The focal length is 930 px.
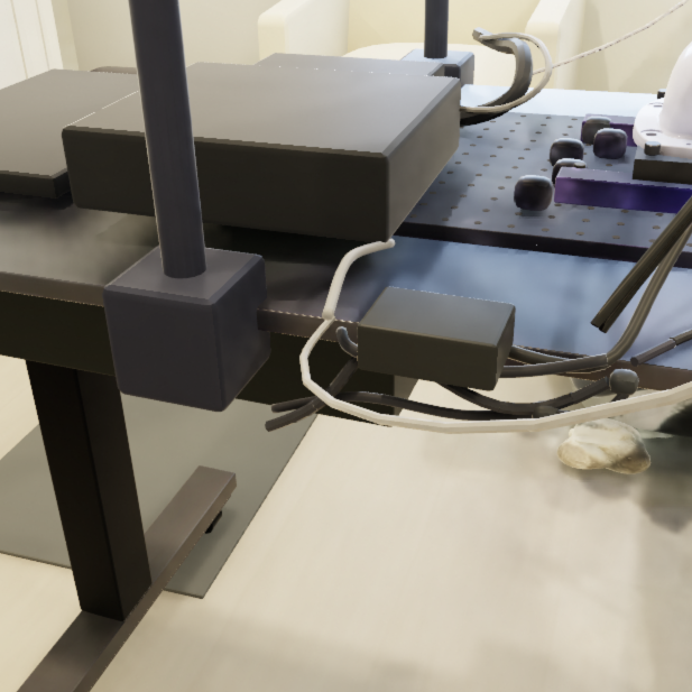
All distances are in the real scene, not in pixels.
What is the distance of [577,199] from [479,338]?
25.5cm

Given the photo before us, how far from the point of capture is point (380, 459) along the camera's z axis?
1699 millimetres

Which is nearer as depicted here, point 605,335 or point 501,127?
point 605,335

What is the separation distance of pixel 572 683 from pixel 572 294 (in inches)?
32.26

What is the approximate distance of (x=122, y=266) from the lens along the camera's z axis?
0.678 meters

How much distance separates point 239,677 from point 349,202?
0.867 meters

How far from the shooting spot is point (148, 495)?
5.309 ft

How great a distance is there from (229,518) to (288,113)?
0.993m

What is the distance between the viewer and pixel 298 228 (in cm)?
64.7

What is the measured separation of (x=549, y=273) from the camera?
25.16 inches

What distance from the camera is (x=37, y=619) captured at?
1.383 metres

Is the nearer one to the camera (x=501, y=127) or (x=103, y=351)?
(x=103, y=351)

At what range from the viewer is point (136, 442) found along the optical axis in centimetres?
175.8

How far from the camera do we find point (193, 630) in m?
1.353

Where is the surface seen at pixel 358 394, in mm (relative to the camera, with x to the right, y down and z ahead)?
(7, 29, 563)

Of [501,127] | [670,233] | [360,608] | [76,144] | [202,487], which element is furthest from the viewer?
[202,487]

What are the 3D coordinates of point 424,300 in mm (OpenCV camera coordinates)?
(46, -27, 544)

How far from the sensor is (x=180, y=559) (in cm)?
139.6

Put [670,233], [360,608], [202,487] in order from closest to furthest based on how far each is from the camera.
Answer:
[670,233] < [360,608] < [202,487]

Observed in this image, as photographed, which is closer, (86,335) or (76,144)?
(76,144)

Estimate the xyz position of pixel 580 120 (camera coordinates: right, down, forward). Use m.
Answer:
(0.229, -0.220, 0.904)

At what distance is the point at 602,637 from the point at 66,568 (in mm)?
824

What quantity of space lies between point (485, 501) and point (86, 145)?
1087mm
